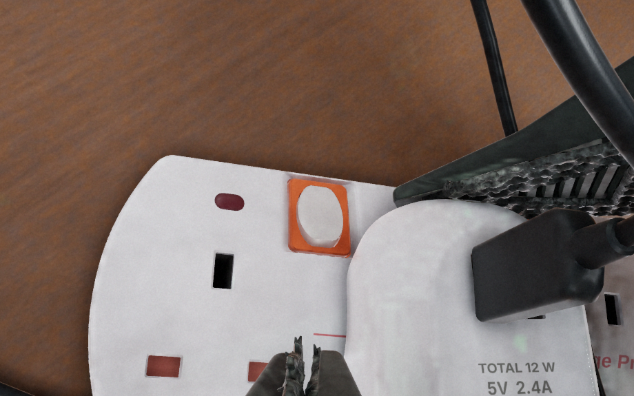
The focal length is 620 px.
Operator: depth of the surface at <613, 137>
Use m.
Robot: Estimated at 0.061 meters.
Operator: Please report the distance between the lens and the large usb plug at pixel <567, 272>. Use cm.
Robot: Estimated at 9.7 centimeters.
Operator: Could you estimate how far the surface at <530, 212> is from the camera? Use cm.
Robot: 16.4 centimeters from the camera.
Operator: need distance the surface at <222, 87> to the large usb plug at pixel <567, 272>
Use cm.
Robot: approx 12.4 centimeters
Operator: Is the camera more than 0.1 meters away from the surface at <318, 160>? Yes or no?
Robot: yes
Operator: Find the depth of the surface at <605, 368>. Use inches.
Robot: It's 6.6 inches away.
